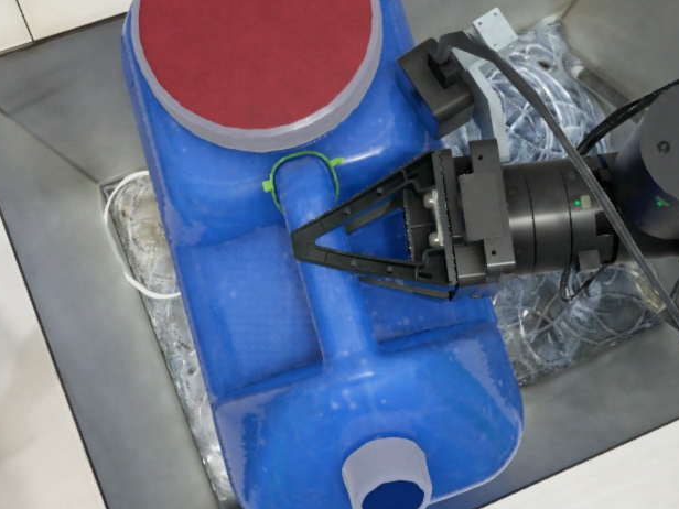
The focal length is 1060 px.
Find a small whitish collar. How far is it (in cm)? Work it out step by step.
Position in the image: (392, 467)
Edges: (348, 494), (427, 469)
Size in the image = sqrt((427 - 348)^2 + (494 - 469)^2) = 83 px
True size: about 4.1 cm
Distance from the camera = focal length * true size / size in the image = 1060 * 4.1 / 83 = 52.4 cm
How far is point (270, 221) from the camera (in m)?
0.587
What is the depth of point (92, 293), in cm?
89.6
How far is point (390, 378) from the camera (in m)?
0.512
